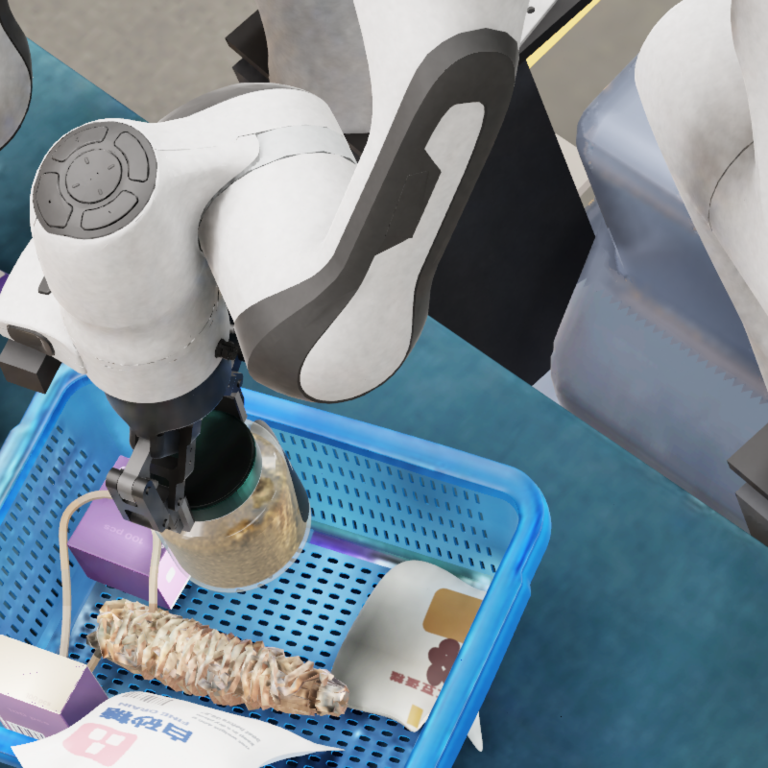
### Measure the width of the shaggy beige cylinder at 143,641 from the image. Report lengths in cm. Reply in plain English.
In reality, the shaggy beige cylinder at 143,641 is 4 centimetres wide.

### What is the longest dimension of the shaggy beige cylinder at 143,641? Report lengths in cm. Reply in plain English.
Judging from the image, the shaggy beige cylinder at 143,641 is about 16 centimetres long.

### If I'm looking through this camera, how far away is the shaggy beige cylinder at 143,641? Report lengths in cm. Reply in plain English.
The shaggy beige cylinder at 143,641 is at a depth of 272 centimetres.

